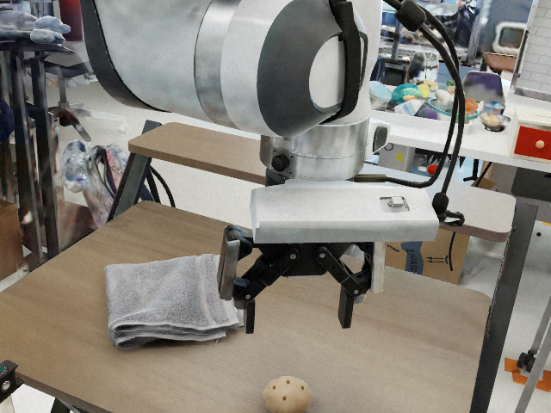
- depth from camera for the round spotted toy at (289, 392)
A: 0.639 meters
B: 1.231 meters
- A
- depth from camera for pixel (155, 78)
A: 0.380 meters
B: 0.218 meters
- A
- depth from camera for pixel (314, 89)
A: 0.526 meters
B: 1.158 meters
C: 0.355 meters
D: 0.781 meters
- C
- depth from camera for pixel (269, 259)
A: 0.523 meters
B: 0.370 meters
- A
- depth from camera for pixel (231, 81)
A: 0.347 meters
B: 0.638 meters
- A
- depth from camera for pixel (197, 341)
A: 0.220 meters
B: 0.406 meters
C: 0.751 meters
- C
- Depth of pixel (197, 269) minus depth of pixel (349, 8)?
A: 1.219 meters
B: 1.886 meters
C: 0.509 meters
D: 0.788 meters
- C
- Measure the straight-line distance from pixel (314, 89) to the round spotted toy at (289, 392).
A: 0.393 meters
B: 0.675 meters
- A
